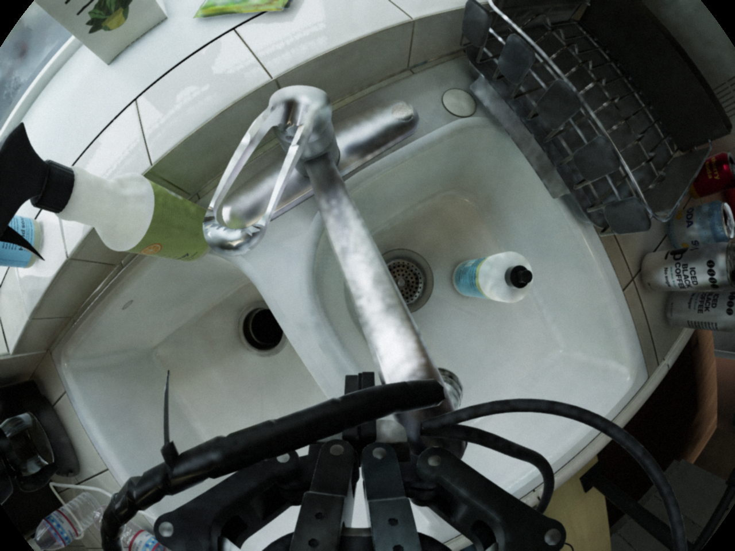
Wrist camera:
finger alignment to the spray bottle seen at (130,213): 175 mm to the left; 79 mm up
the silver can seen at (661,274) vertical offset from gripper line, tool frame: 3 mm up
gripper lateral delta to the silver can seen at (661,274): 396 mm to the right
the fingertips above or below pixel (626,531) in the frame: above
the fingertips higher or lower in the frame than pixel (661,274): lower
